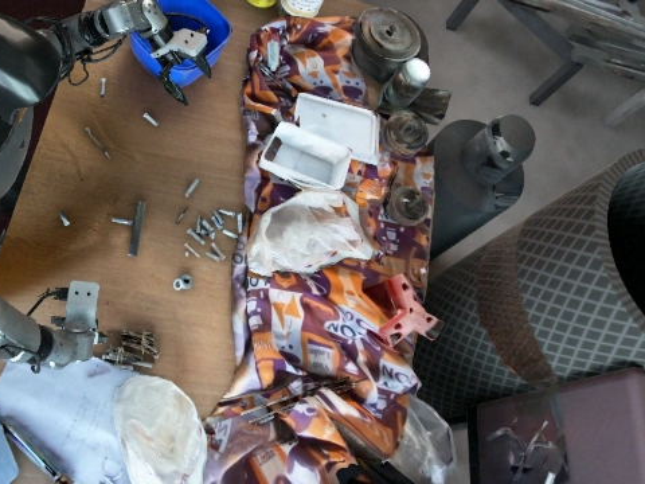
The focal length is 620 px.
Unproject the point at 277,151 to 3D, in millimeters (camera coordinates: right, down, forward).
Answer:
(-105, -211, 1453)

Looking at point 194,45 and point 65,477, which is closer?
point 65,477

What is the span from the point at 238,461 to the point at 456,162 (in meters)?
1.04

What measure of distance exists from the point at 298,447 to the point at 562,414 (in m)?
0.62

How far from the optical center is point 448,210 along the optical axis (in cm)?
180.5

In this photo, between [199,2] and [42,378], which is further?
[199,2]

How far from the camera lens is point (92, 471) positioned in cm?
109.1

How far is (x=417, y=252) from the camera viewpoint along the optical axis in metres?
1.49

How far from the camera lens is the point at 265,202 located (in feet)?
4.49

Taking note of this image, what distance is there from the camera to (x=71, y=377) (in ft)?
3.71

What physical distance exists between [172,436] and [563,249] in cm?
87.3

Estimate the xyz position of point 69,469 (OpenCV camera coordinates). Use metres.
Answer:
(-0.443, 0.398, 1.079)

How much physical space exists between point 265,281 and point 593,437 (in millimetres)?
748

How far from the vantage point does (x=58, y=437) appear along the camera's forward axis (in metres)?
1.09

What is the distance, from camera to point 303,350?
4.224ft

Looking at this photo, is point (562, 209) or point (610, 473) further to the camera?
point (562, 209)

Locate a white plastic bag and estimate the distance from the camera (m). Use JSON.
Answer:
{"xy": [147, 426], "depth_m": 1.105}

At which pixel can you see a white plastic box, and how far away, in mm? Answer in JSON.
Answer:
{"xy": [312, 163], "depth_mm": 1474}

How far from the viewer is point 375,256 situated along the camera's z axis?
144.5 cm
